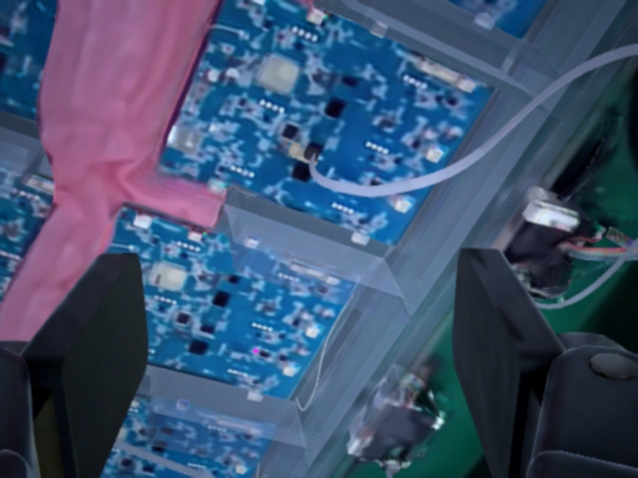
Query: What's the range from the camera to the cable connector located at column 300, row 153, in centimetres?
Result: Around 36.3cm
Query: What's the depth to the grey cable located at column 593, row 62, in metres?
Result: Around 0.311m
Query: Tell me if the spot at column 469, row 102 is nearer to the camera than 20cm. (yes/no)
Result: No
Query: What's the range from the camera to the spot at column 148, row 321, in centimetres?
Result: Around 42.0cm
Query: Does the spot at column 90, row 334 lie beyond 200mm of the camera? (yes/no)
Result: No
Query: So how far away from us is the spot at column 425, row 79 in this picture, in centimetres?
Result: Around 35.5cm
